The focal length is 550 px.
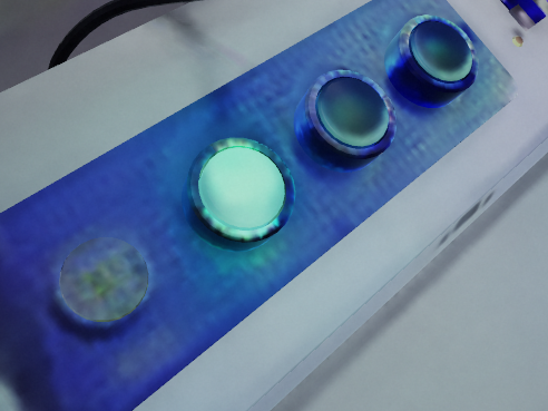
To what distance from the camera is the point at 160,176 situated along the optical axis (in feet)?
0.565

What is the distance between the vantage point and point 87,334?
0.151 m

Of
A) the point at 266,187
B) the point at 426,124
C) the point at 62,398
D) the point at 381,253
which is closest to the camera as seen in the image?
the point at 62,398

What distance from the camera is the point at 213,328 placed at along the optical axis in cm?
16.2

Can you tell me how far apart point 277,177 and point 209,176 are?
0.069ft

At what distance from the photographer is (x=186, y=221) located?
17.0 centimetres

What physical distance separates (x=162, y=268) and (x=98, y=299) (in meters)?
0.020

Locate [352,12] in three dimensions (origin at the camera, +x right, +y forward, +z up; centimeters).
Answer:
(3.1, 21.7, 7.6)

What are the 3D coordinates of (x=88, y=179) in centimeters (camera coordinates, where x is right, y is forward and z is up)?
(-5.6, 16.5, 0.8)

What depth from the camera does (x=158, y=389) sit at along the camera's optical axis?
153mm

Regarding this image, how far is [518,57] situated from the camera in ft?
0.777

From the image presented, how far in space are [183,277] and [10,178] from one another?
0.191ft

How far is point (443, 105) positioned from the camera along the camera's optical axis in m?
0.214

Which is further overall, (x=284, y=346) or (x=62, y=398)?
(x=284, y=346)

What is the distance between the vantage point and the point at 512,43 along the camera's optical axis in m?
0.239

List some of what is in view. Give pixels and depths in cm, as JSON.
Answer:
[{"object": "lit console button", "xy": [236, 197], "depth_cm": 16.2}]

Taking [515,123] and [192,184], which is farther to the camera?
[515,123]

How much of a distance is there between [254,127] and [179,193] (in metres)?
0.036
